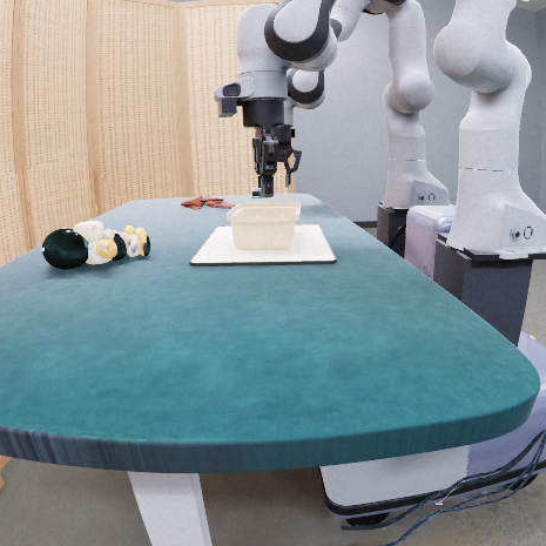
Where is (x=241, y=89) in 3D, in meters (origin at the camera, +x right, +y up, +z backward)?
(-0.053, 0.307, -0.634)

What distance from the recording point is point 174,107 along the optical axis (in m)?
1.854

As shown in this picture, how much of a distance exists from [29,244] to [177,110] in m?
1.028

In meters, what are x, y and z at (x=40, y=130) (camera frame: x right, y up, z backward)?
(-0.835, 0.503, -1.230)

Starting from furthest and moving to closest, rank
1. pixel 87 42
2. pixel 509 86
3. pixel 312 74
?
pixel 87 42, pixel 312 74, pixel 509 86

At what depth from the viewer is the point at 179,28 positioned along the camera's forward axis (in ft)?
5.747

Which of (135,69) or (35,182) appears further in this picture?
(135,69)

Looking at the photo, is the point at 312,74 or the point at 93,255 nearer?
the point at 93,255

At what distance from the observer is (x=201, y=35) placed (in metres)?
1.774

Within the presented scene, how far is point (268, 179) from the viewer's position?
698mm

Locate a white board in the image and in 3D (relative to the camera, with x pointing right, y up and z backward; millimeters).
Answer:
(221, 255), at (-82, 28, -639)

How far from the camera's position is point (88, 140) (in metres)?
1.565

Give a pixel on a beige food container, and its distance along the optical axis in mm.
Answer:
[250, 223], 646 mm

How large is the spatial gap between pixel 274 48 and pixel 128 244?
0.386m

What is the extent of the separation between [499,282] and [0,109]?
1396mm

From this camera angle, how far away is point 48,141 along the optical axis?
1289 mm

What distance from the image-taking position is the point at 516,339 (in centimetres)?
65.9

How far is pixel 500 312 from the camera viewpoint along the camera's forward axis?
643 millimetres

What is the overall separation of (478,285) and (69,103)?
155.9 centimetres
